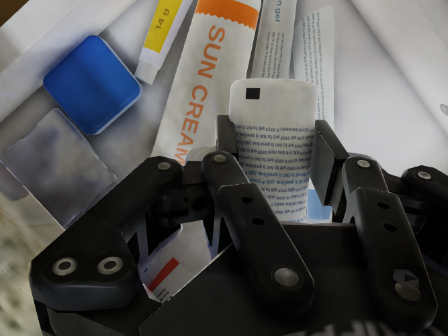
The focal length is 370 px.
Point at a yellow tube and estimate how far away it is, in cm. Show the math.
Position in the image: (163, 22)
Endpoints: (155, 10), (181, 22)
Size in the image = sqrt((181 - 155)^2 + (22 - 10)^2) = 29 px
True size ≈ 1.7 cm
Distance = focal length * true size / size in the image = 370 * 1.7 / 29 = 21.7 cm
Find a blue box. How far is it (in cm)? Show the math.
Position in the image: (102, 80)
Endpoints: (66, 55), (119, 115)
Size in the image = sqrt((119 - 66)^2 + (115 - 55)^2) = 80 px
True size ≈ 4.5 cm
Distance = focal length * true size / size in the image = 370 * 4.5 / 80 = 20.8 cm
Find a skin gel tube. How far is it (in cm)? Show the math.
Position in the image: (281, 33)
Endpoints: (260, 20), (294, 24)
Size in the image = sqrt((294 - 260)^2 + (24 - 20)^2) = 34 px
True size ≈ 2.0 cm
Distance = focal length * true size / size in the image = 370 * 2.0 / 34 = 21.8 cm
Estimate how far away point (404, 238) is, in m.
0.088
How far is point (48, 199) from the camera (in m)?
0.240
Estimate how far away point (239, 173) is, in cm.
11.7
